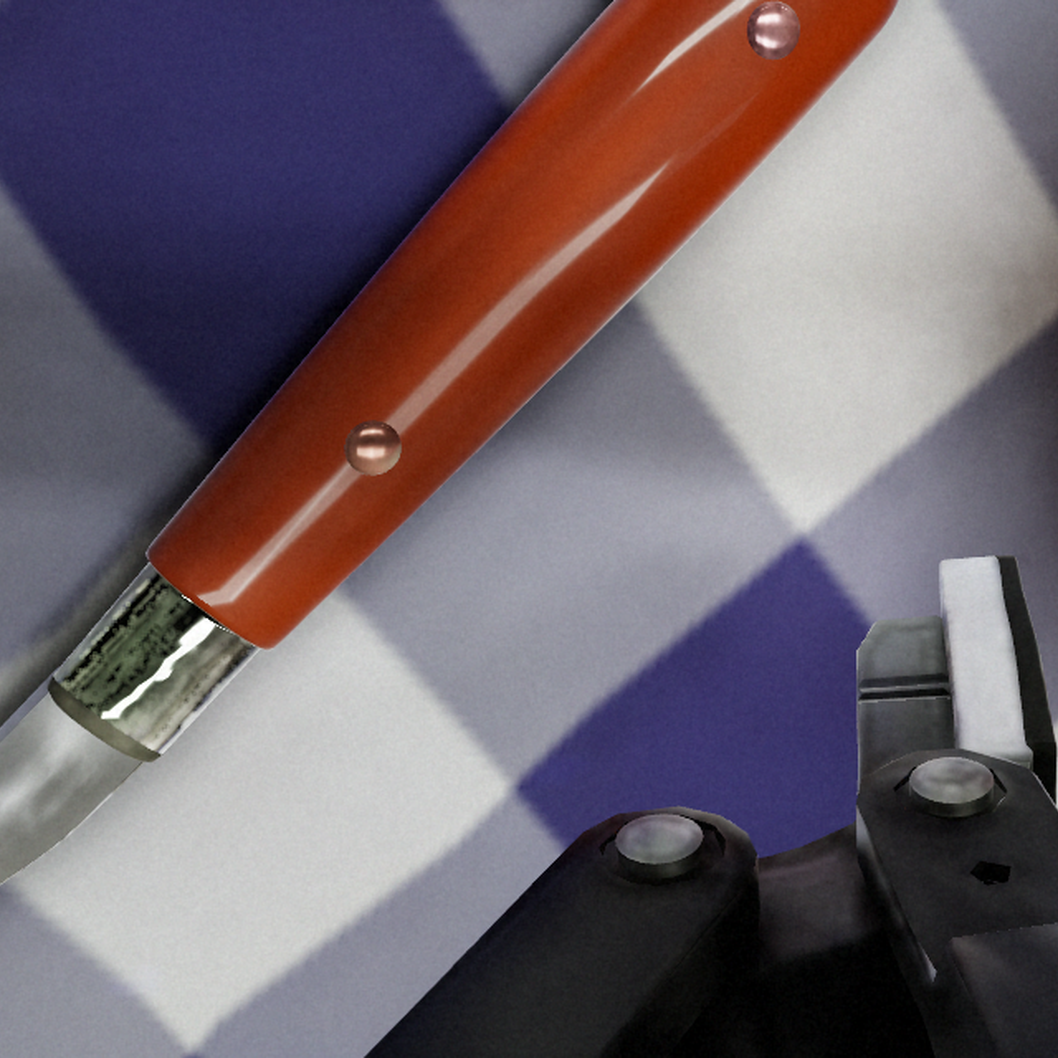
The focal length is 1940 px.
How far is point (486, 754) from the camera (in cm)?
19.7
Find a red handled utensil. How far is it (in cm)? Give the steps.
Position in the image: (381, 382)
Opposite edges: (307, 353), (445, 482)
Apparent size = √((445 - 307)² + (482 - 353)²) = 189 px
Real size ≈ 1.7 cm
Distance = focal length · real size / apparent size = 1940 · 1.7 / 189 = 17.4 cm
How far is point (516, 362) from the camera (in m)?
0.173
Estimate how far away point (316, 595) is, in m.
0.175
